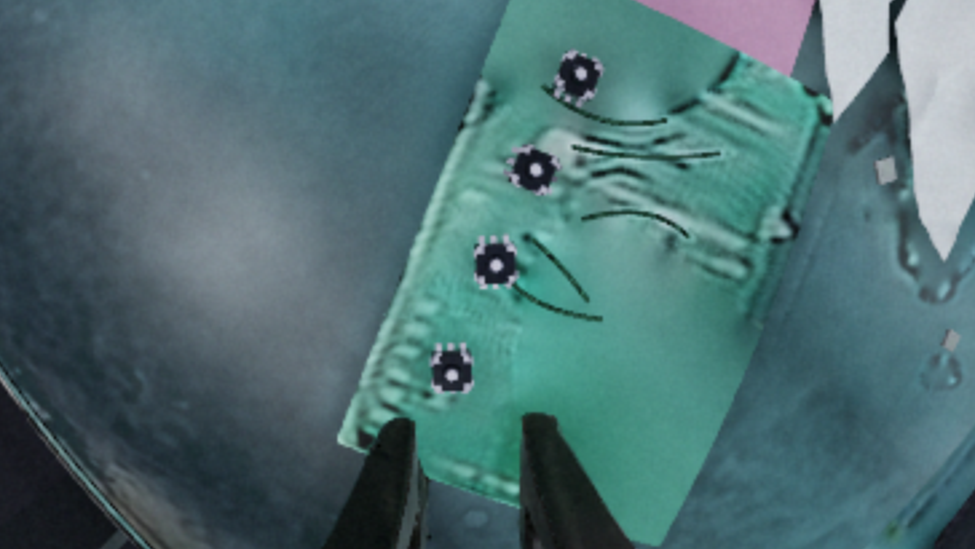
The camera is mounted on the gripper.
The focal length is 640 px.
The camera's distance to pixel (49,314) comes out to 13 centimetres.
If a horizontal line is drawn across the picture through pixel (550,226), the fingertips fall below it.
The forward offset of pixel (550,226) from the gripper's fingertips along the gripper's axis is 4 centimetres.
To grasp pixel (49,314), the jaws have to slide left.
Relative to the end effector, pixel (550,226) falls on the right.
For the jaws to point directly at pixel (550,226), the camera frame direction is up.
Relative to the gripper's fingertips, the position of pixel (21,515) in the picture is lower.
